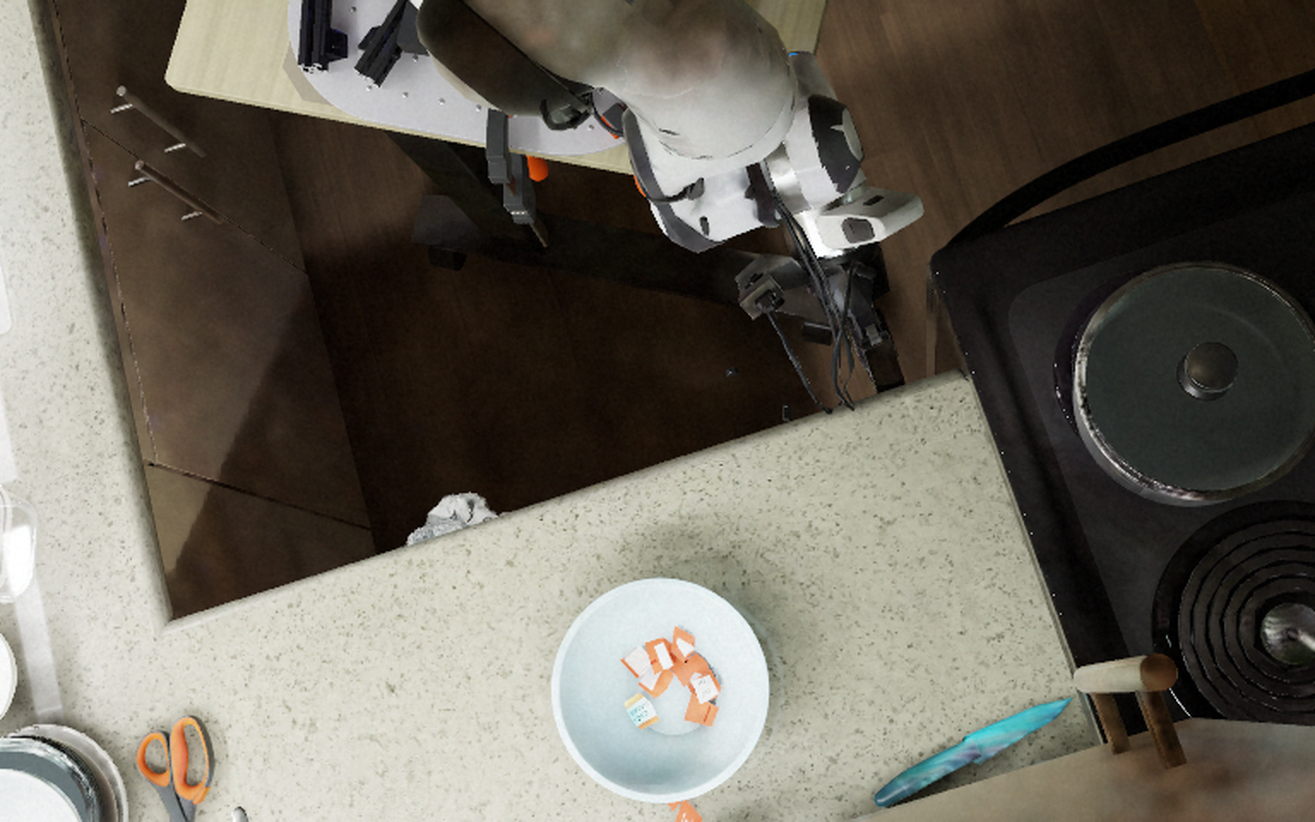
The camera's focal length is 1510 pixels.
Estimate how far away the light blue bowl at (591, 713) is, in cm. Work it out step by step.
Real size: about 18.5 cm
Opposite edges: (660, 577), (660, 803)
Size in the image = 803 - 577 = 226 px
Distance = focal length * real size / size in the image = 1510 * 18.5 / 226 = 123.6 cm
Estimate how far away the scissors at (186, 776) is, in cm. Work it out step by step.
Real size: about 7.7 cm
Opposite edges: (163, 729), (200, 803)
Size in the image = sqrt((200 - 163)^2 + (803 - 729)^2) = 83 px
Distance = focal length * real size / size in the image = 1510 * 7.7 / 83 = 140.1 cm
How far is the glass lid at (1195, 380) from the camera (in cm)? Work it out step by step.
Real size: about 19.0 cm
Opposite edges: (1195, 260), (1195, 499)
Size in the image = 499 - 260 = 239 px
Distance = focal length * real size / size in the image = 1510 * 19.0 / 239 = 120.0 cm
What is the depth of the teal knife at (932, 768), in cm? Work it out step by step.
Real size: about 9.8 cm
Opposite edges: (873, 801), (975, 745)
Size in the image = sqrt((975 - 873)^2 + (801 - 745)^2) = 116 px
Distance = focal length * real size / size in the image = 1510 * 9.8 / 116 = 127.6 cm
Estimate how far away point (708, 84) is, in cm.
94.2
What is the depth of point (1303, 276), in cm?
127.2
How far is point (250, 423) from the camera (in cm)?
188.1
